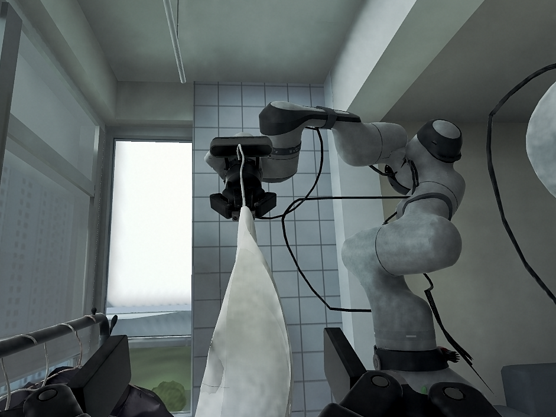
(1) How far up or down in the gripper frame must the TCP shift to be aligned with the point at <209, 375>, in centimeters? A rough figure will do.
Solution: 10 centimeters down
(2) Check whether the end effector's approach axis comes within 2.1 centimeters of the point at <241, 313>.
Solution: no
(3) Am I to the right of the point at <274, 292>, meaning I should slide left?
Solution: no
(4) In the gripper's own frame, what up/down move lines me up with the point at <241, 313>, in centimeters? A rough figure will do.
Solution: 4 centimeters down
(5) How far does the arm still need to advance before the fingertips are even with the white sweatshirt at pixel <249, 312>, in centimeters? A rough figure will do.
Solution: about 12 centimeters
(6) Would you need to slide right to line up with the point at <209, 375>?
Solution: no
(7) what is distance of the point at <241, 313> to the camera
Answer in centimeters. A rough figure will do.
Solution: about 29 centimeters
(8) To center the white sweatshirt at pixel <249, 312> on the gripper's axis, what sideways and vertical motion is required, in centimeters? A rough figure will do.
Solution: 1 centimeter right; 4 centimeters down
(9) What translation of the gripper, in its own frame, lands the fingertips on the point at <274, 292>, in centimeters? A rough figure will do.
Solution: 3 centimeters right, 2 centimeters down and 13 centimeters forward
